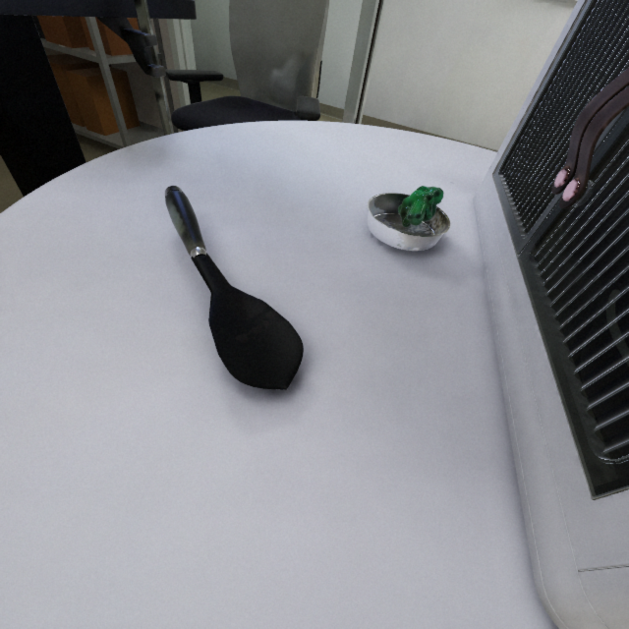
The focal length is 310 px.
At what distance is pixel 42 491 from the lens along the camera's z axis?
15.2cm

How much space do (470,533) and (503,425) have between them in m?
0.077

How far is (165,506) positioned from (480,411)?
20.1cm

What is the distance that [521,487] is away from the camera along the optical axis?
0.586ft

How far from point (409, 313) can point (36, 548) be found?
0.884 ft

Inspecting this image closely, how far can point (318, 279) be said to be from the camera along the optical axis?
28.8 cm

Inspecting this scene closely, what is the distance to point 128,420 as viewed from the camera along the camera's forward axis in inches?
7.10

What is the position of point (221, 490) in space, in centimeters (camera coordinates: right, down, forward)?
(-4.9, 9.2, 16.2)

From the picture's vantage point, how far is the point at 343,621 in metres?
0.134

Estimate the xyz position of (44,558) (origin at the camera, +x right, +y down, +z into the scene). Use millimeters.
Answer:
(-119, 107, 136)

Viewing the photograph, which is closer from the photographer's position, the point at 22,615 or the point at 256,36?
the point at 22,615

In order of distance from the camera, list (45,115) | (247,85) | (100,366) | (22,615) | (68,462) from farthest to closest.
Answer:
(247,85) > (45,115) > (100,366) > (68,462) > (22,615)

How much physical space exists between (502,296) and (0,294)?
40.2cm

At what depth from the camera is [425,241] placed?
12.79 inches

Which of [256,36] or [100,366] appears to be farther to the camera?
[256,36]

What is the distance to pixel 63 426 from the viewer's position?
6.84 inches

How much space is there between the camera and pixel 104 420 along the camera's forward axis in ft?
0.586
